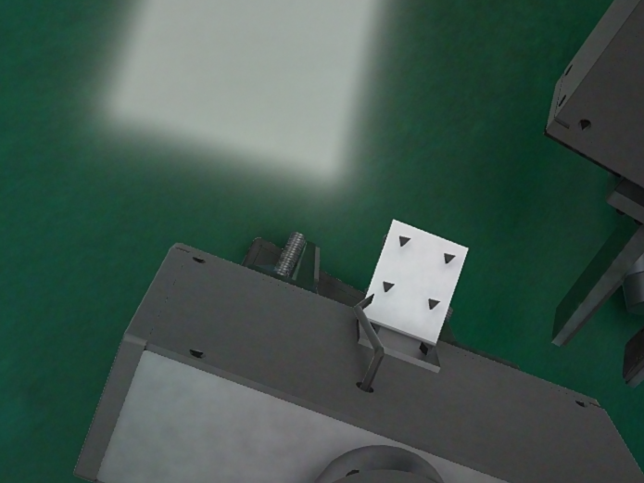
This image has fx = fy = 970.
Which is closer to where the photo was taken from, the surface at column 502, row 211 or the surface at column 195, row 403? The surface at column 195, row 403
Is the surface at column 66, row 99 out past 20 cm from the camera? Yes
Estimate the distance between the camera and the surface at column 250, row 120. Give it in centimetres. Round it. About 51 cm
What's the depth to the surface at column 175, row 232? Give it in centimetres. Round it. About 49 cm
